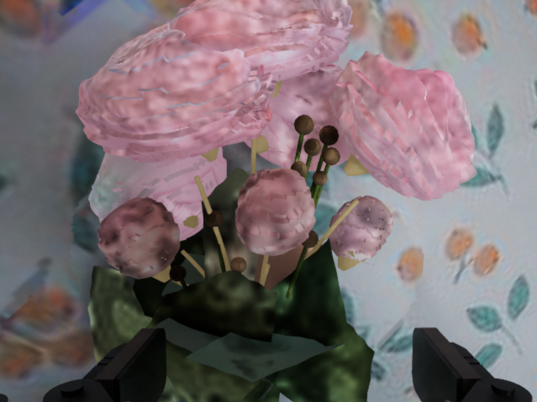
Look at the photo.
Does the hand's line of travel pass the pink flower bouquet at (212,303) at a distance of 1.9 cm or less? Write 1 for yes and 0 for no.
0
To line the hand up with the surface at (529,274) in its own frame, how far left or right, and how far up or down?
right by 18.2 cm and down by 1.6 cm
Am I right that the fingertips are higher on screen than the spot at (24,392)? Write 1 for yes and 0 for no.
1
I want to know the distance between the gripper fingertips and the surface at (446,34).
20.8 cm
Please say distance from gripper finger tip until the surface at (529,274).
24.3 cm
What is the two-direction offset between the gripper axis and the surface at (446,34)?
right by 9.5 cm and up by 14.6 cm
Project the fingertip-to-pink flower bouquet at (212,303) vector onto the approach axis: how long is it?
0.6 cm
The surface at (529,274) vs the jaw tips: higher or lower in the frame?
higher
